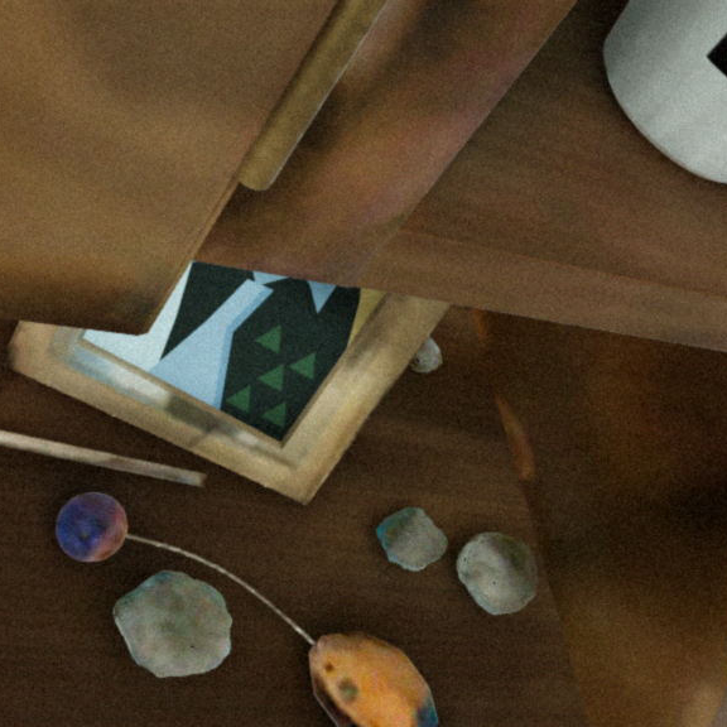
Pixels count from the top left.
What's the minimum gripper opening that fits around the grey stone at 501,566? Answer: It's about 4.8 centimeters across.
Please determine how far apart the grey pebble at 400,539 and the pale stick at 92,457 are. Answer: Roughly 16.4 centimeters.
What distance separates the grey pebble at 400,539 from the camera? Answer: 58.8 centimeters from the camera.
